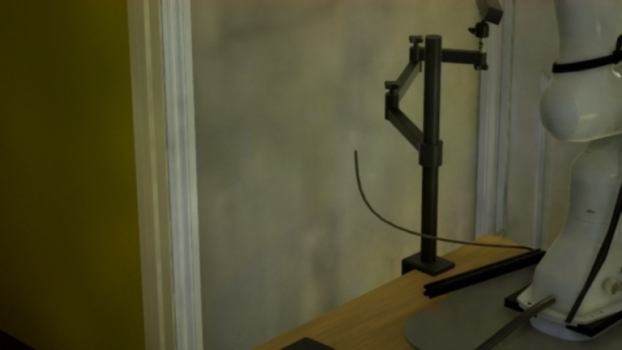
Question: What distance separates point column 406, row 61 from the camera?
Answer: 11.4 feet or so.

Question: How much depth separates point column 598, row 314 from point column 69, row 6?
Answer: By about 3.6 feet.

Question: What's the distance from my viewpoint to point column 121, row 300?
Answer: It's about 12.0 feet away.

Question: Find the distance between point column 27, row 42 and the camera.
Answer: Approximately 12.1 feet.

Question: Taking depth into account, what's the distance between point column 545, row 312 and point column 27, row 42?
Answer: I get 5.7 feet.

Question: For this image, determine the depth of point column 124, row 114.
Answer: About 11.3 feet.

